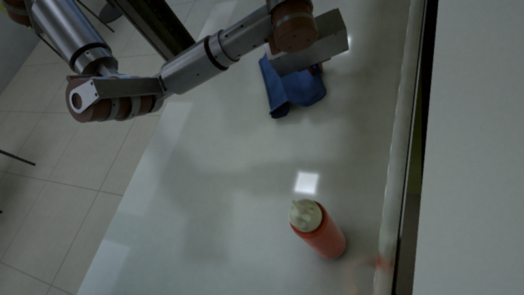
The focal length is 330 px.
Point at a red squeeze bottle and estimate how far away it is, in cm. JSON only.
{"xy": [327, 239], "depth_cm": 44.5}
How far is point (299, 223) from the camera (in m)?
0.405
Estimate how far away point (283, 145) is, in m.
0.669
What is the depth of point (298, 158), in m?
0.640
